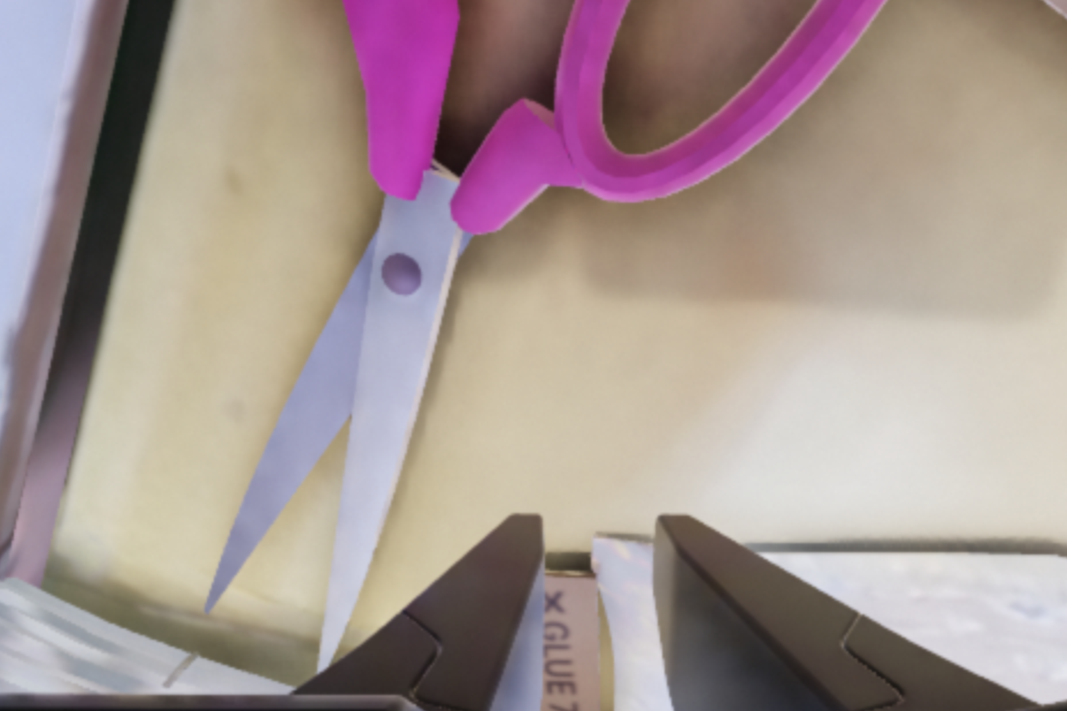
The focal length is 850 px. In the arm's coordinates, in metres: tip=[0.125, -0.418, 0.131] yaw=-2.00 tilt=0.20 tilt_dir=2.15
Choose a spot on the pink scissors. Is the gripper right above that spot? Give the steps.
Pink scissors: at (366, 371)
Going straight down, the gripper lands at: (609, 327)
Offset right in the image ≈ -0.049 m
Offset up in the image ≈ -0.008 m
Image right, in the arm's axes = (cos(yaw), sin(yaw)) = (cos(-2.00), sin(-2.00)) = (-0.416, -0.909)
Image up, in the arm's axes = (-sin(yaw), cos(yaw)) = (0.909, -0.416)
Move = offset right × image right + offset up × image up = -0.049 × (-0.416, -0.909) + (-0.008) × (0.909, -0.416) = (0.013, 0.048) m
New position = tip + move = (0.125, -0.418) + (0.013, 0.048) = (0.138, -0.370) m
Length of the move = √(0.013² + 0.048²) = 0.050 m
Lined up (within 0.02 m)? 0.050 ≥ 0.02, so no
